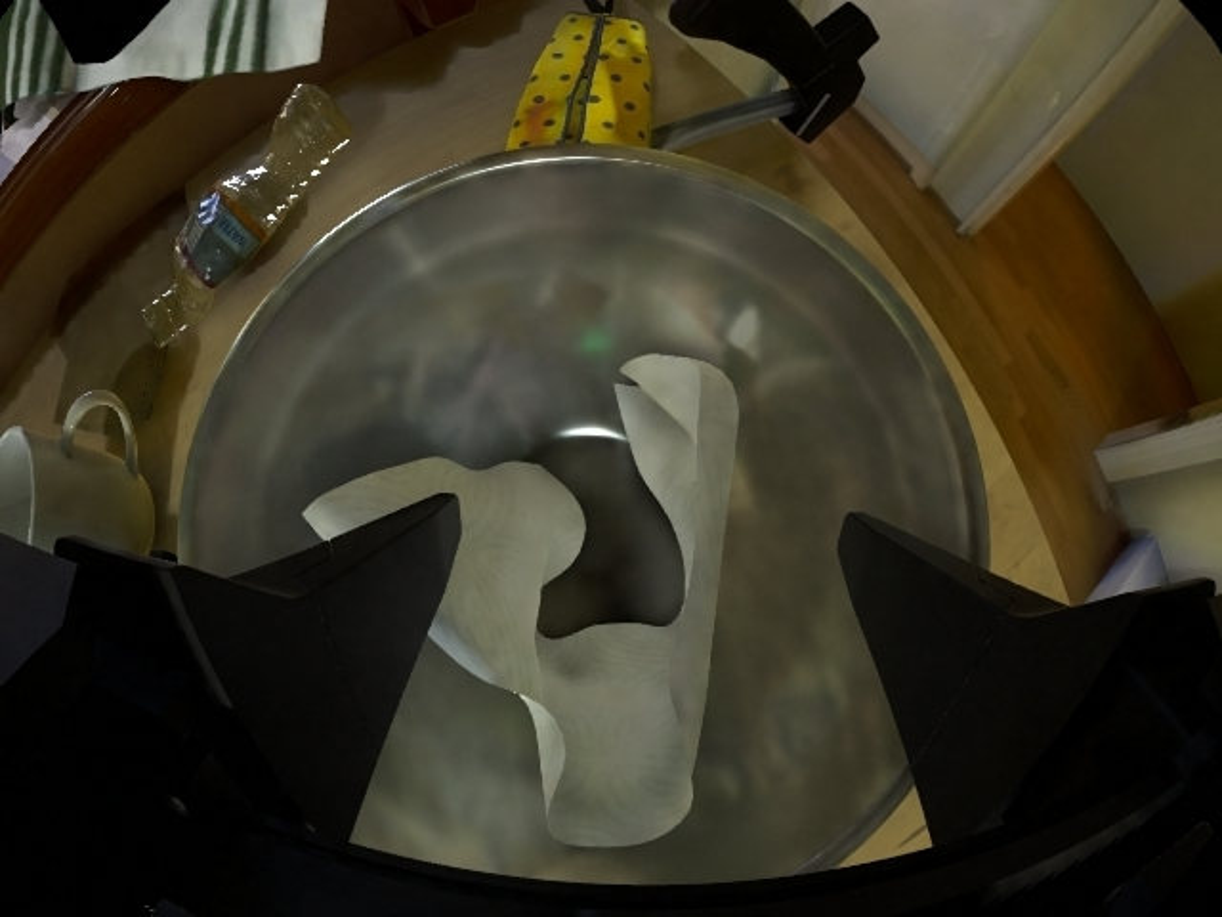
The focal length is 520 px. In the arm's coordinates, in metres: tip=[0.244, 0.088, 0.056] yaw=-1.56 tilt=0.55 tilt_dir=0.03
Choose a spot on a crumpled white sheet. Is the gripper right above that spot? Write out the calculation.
Crumpled white sheet: at (602, 677)
Going straight down, the gripper lands at: (637, 535)
Gap right in the image: about -0.011 m
Gap up in the image: about -0.054 m
Image right, in the arm's axes = (cos(yaw), sin(yaw)) = (cos(-1.56), sin(-1.56)) = (0.011, -1.000)
Image up, in the arm's axes = (-sin(yaw), cos(yaw)) = (1.000, 0.011)
Move = gap right * image right + gap up * image up = -0.011 * (0.011, -1.000) + (-0.054) * (1.000, 0.011) = (-0.054, 0.010) m
Target = tip + move = (0.244, 0.088) + (-0.054, 0.010) = (0.190, 0.098) m
Distance to move = sqrt((-0.054)^2 + 0.010^2) = 0.055 m
Lined up (within 0.02 m)? 0.055 >= 0.02, so no
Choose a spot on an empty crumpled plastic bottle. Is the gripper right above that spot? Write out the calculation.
Empty crumpled plastic bottle: at (294, 155)
Going straight down, the gripper lands at: (637, 535)
Gap right in the image: about -0.199 m
Gap up in the image: about 0.193 m
Image right, in the arm's axes = (cos(yaw), sin(yaw)) = (cos(-1.56), sin(-1.56)) = (0.011, -1.000)
Image up, in the arm's axes = (-sin(yaw), cos(yaw)) = (1.000, 0.011)
Move = gap right * image right + gap up * image up = -0.199 * (0.011, -1.000) + 0.193 * (1.000, 0.011) = (0.191, 0.201) m
Target = tip + move = (0.244, 0.088) + (0.191, 0.201) = (0.435, 0.289) m
Distance to move = sqrt(0.191^2 + 0.201^2) = 0.277 m
Lined up (within 0.02 m)? 0.277 >= 0.02, so no
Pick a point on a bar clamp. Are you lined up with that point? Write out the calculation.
Bar clamp: at (772, 23)
Going straight down, the gripper lands at: (637, 535)
Gap right in the image: about 0.053 m
Gap up in the image: about 0.222 m
Image right, in the arm's axes = (cos(yaw), sin(yaw)) = (cos(-1.56), sin(-1.56)) = (0.011, -1.000)
Image up, in the arm's axes = (-sin(yaw), cos(yaw)) = (1.000, 0.011)
Move = gap right * image right + gap up * image up = 0.053 * (0.011, -1.000) + 0.222 * (1.000, 0.011) = (0.223, -0.051) m
Target = tip + move = (0.244, 0.088) + (0.223, -0.051) = (0.467, 0.037) m
Distance to move = sqrt(0.223^2 + (-0.051)^2) = 0.229 m
Lined up (within 0.02 m)? 0.229 >= 0.02, so no
